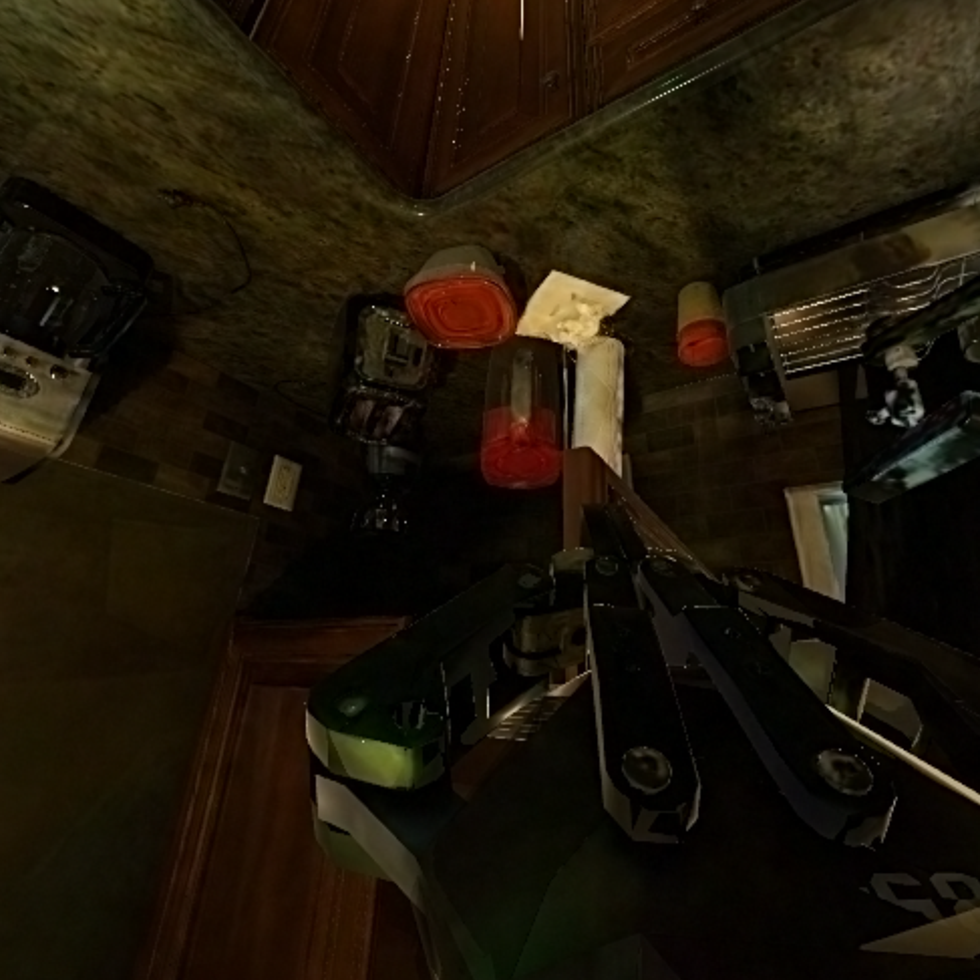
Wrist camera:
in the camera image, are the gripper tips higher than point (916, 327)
no
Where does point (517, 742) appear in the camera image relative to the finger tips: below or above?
below
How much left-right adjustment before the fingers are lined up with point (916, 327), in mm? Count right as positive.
311
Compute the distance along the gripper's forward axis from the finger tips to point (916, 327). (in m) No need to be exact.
0.29
